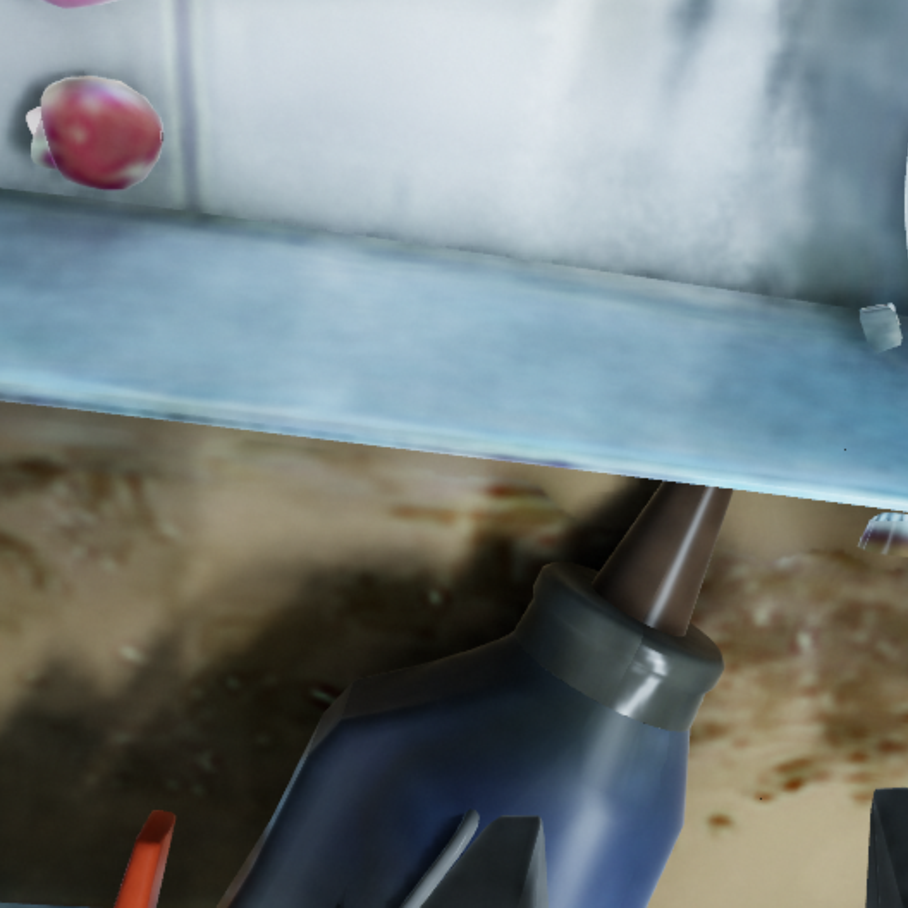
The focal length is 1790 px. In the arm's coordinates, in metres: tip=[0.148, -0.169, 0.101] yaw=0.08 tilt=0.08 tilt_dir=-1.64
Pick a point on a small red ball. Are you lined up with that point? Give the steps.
Small red ball: pixel (126, 141)
Spot straight below the gripper: (714, 454)
Offset right in the picture ~ -0.048 m
Offset up in the picture ~ 0.026 m
Picture right, in the arm's axes = (cos(yaw), sin(yaw)) = (cos(0.08), sin(0.08)) = (0.997, 0.080)
Picture up, in the arm's axes = (-sin(yaw), cos(yaw)) = (-0.080, 0.997)
Move = offset right * picture right + offset up * picture up = -0.048 * (0.997, 0.080) + 0.026 * (-0.080, 0.997) = (-0.050, 0.022) m
Target = tip + move = (0.148, -0.169) + (-0.050, 0.022) = (0.098, -0.147) m
Distance to move = sqrt((-0.050)**2 + 0.022**2) = 0.055 m
Lined up (within 0.02 m)? 0.055 >= 0.02, so no
